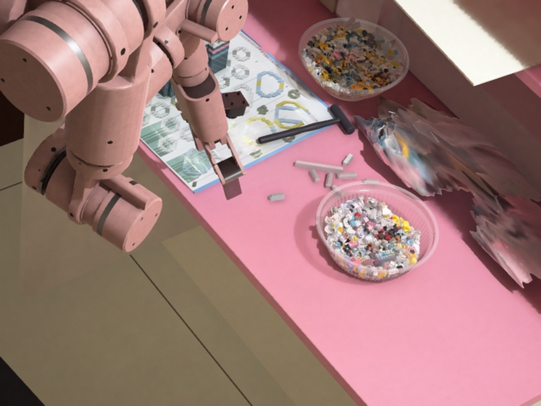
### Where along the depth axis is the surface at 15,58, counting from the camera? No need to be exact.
The camera is 4 feet from the surface at 15,58.

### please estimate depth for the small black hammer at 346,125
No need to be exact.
I'd estimate 7 feet.

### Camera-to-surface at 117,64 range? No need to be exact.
5 feet or so.

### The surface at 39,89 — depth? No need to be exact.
The camera is 4 feet from the surface at 39,89.

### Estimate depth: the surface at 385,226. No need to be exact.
7 feet.

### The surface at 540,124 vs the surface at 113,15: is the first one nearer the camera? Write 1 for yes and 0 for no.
0

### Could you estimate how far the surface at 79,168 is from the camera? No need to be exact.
Roughly 5 feet.

